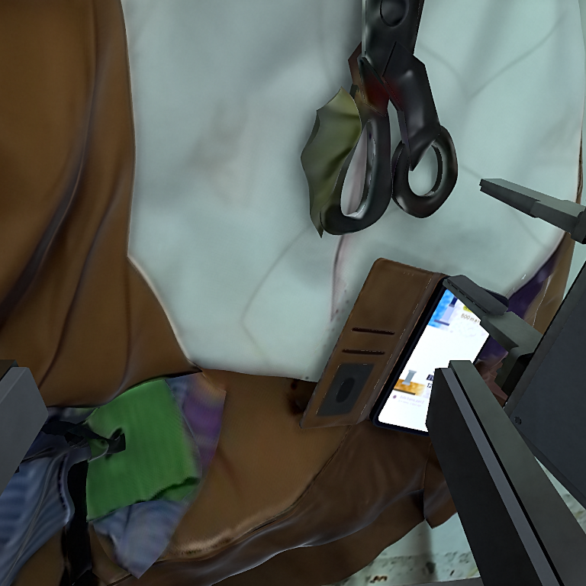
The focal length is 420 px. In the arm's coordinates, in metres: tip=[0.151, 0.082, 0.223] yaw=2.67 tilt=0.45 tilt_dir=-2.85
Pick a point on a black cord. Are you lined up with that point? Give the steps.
Black cord: at (78, 495)
Spot straight below the gripper: (164, 247)
Offset right in the picture ≈ -0.067 m
Offset up in the picture ≈ -0.159 m
Picture right, in the arm's axes = (cos(yaw), sin(yaw)) = (cos(2.67), sin(2.67)) = (-0.891, 0.454)
Picture up, in the arm's axes = (-sin(yaw), cos(yaw)) = (-0.454, -0.891)
Move = offset right · picture right + offset up · picture up = -0.067 · (-0.891, 0.454) + (-0.159) · (-0.454, -0.891) = (0.132, 0.111) m
Goal = tip + move = (0.151, 0.082) + (0.132, 0.111) = (0.283, 0.193) m
Distance to move = √(0.132² + 0.111²) = 0.172 m
Lined up (within 0.02 m)? 0.172 ≥ 0.02, so no
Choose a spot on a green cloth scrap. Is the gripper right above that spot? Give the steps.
Green cloth scrap: at (152, 464)
Spot straight below the gripper: (164, 247)
Offset right in the picture ≈ -0.019 m
Offset up in the picture ≈ -0.160 m
Picture right, in the arm's axes = (cos(yaw), sin(yaw)) = (cos(2.67), sin(2.67)) = (-0.891, 0.454)
Picture up, in the arm's axes = (-sin(yaw), cos(yaw)) = (-0.454, -0.891)
Move = offset right · picture right + offset up · picture up = -0.019 · (-0.891, 0.454) + (-0.160) · (-0.454, -0.891) = (0.090, 0.134) m
Goal = tip + move = (0.151, 0.082) + (0.090, 0.134) = (0.241, 0.216) m
Distance to move = √(0.090² + 0.134²) = 0.161 m
Lined up (within 0.02 m)? 0.161 ≥ 0.02, so no
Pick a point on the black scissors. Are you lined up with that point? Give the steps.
Black scissors: at (406, 85)
Spot straight below the gripper: (164, 247)
Offset right in the picture ≈ 0.150 m
Offset up in the picture ≈ 0.099 m
Picture right, in the arm's axes = (cos(yaw), sin(yaw)) = (cos(2.67), sin(2.67)) = (-0.891, 0.454)
Picture up, in the arm's axes = (-sin(yaw), cos(yaw)) = (-0.454, -0.891)
Move = offset right · picture right + offset up · picture up = 0.150 · (-0.891, 0.454) + 0.099 · (-0.454, -0.891) = (-0.179, -0.020) m
Goal = tip + move = (0.151, 0.082) + (-0.179, -0.020) = (-0.028, 0.062) m
Distance to move = √((-0.179)² + (-0.020)²) = 0.180 m
Lined up (within 0.02 m)? 0.180 ≥ 0.02, so no
